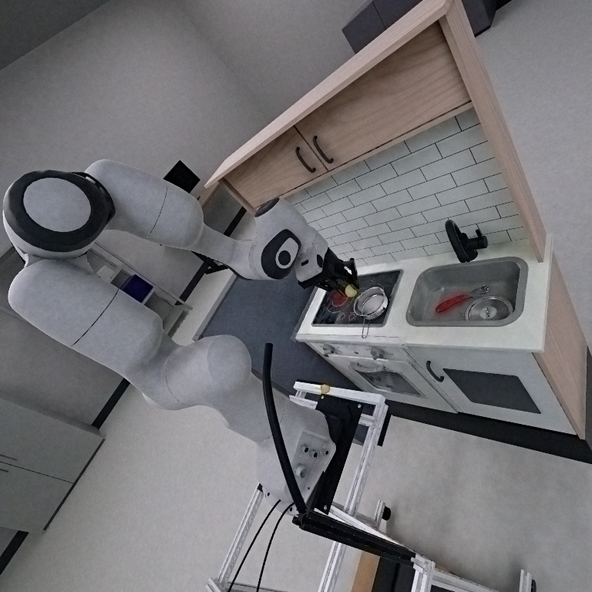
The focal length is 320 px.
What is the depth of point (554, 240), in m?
1.404
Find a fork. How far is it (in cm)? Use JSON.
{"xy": [477, 293], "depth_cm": 77.8}
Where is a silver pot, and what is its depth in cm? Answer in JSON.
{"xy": [362, 307], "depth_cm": 91.8}
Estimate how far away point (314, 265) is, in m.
0.727
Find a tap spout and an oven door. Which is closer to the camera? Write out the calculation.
Tap spout: pixel (449, 224), depth ≈ 67.5 cm
Oven door: pixel (366, 370), depth ≈ 97.2 cm
Compare the depths: 67.5 < 97.2
Answer: tap spout
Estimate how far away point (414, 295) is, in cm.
81.7
